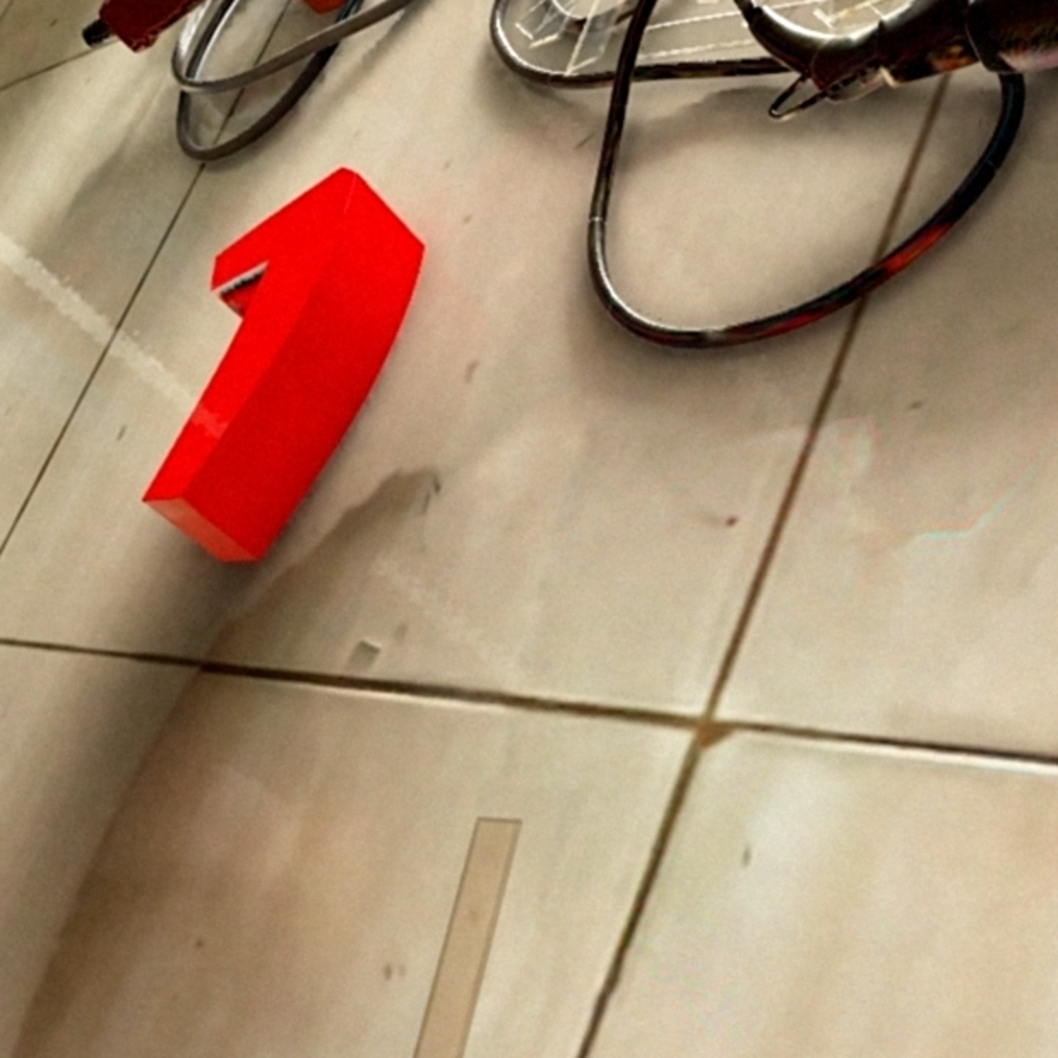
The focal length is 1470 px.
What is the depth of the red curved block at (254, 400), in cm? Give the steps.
Actual size ≈ 14.2 cm
Endpoints: (187, 535), (364, 181)
Size in pixels = sqrt((364 - 187)^2 + (535 - 181)^2) = 396 px
Depth = focal length * actual size / size in pixels = 1470 * 14.2 / 396 = 52.7 cm
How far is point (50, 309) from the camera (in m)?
0.748
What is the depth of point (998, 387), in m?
0.359
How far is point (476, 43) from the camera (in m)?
0.599
